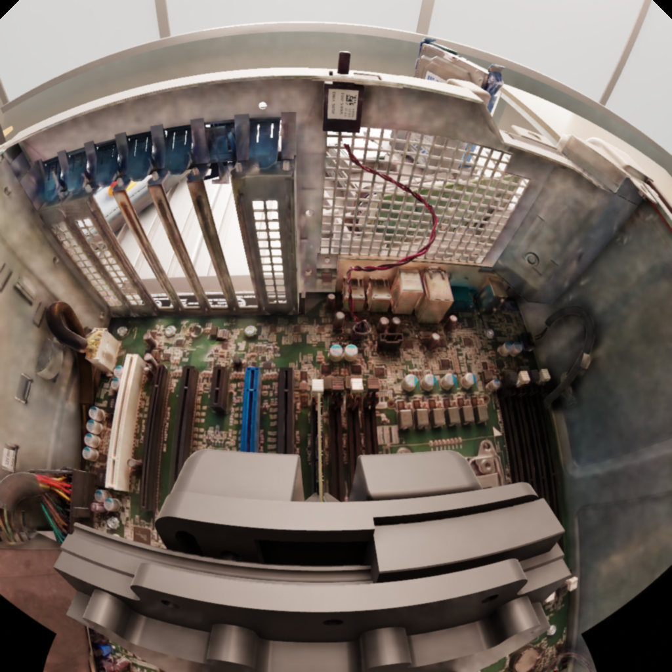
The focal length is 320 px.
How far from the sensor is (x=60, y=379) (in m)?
0.144

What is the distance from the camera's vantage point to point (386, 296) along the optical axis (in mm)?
207

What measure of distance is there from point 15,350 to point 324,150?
0.189 m

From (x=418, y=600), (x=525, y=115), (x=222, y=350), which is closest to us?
(x=418, y=600)

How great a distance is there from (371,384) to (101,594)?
15.8 cm

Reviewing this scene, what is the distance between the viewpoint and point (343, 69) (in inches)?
3.43

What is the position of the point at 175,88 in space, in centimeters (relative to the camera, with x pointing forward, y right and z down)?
(8.1, -5.9, -9.0)

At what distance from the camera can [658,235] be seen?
0.097 meters

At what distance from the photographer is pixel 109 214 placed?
243mm

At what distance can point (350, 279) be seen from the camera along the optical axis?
16.9 cm

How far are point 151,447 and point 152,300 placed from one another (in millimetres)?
98

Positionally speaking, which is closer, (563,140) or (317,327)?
(563,140)

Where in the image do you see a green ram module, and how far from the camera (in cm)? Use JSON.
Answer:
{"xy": [319, 460], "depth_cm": 13.4}

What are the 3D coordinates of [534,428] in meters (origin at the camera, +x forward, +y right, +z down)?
(0.183, 0.136, 0.063)

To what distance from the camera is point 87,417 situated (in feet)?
0.524

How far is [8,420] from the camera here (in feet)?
0.317

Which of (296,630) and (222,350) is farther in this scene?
(222,350)

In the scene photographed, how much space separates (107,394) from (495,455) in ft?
0.839
